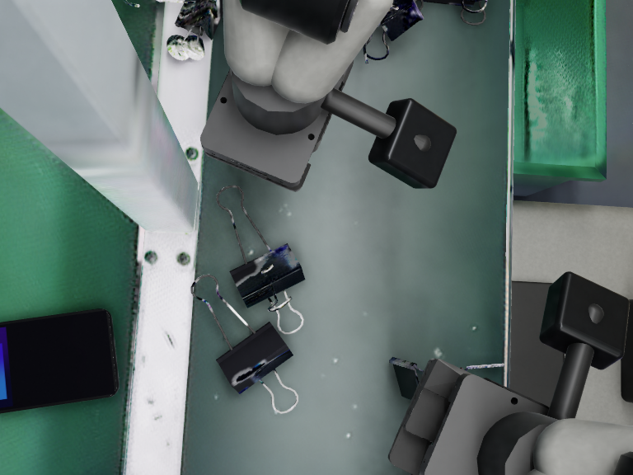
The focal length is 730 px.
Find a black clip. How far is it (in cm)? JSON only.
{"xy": [252, 360], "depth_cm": 55.2}
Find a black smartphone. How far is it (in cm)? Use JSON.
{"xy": [74, 340], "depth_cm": 56.0}
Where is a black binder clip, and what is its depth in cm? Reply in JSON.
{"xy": [260, 270], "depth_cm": 56.8}
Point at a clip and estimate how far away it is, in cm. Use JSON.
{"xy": [188, 45], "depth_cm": 58.9}
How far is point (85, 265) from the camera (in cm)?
57.7
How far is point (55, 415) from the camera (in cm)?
56.0
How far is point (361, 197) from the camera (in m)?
0.59
